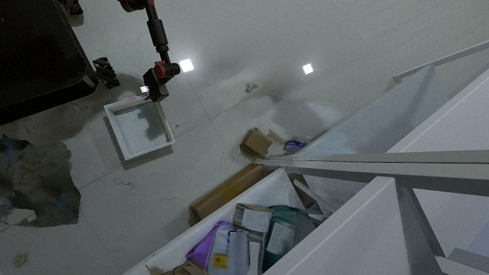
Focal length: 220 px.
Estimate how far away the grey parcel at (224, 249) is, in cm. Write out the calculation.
Real span ≈ 16.1 cm
Opposite edges: (210, 249), (249, 249)
Span in pixels = 249 − 210 = 39 px
Depth = focal length × real span / span in pixels = 220 × 16.1 / 39 = 90.8 cm
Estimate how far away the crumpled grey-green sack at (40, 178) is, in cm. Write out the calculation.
Real span ≈ 34.8 cm
Opposite edges: (40, 143), (40, 220)
Span in pixels = 220 − 143 = 77 px
Depth = focal length × real span / span in pixels = 220 × 34.8 / 77 = 99.4 cm
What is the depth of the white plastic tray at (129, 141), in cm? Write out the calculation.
Real span ≈ 30.4 cm
Opposite edges: (128, 96), (150, 151)
Span in pixels = √((150 − 128)² + (151 − 96)²) = 59 px
Depth = focal length × real span / span in pixels = 220 × 30.4 / 59 = 113.4 cm
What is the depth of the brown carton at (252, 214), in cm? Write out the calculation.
Real span ≈ 9.5 cm
Opposite edges: (250, 230), (254, 206)
Span in pixels = √((254 − 250)² + (230 − 206)²) = 24 px
Depth = focal length × real span / span in pixels = 220 × 9.5 / 24 = 87.1 cm
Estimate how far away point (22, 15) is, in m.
0.851
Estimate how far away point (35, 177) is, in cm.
92.7
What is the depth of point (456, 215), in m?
0.713
